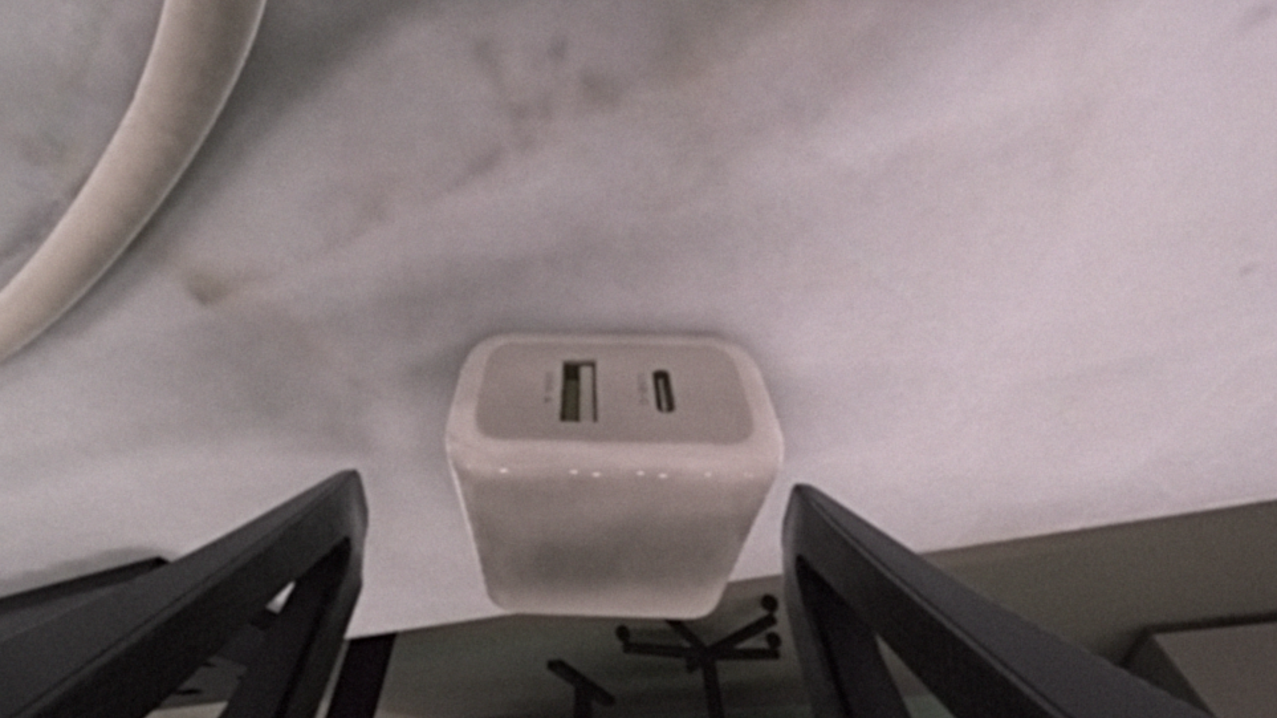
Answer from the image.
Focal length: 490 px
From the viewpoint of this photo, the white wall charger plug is 6.6 cm away.
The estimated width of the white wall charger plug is 4.2 cm.
